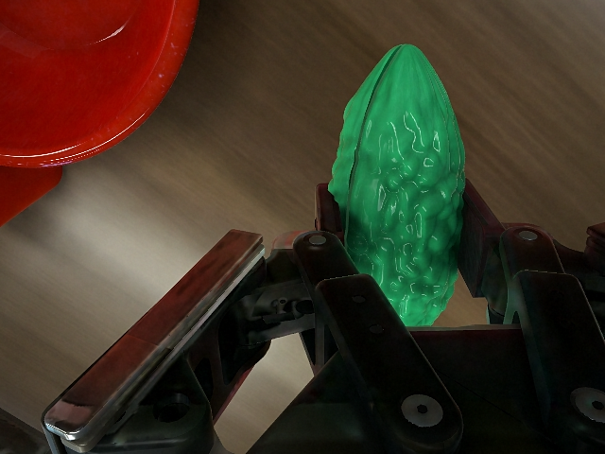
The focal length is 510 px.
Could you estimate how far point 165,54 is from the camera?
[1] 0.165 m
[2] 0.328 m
1
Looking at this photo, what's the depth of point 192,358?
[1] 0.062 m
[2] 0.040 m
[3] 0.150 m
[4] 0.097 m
4
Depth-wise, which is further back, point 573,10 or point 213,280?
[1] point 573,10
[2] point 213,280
1
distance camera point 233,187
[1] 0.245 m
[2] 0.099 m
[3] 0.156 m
1
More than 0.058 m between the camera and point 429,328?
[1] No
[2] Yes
2
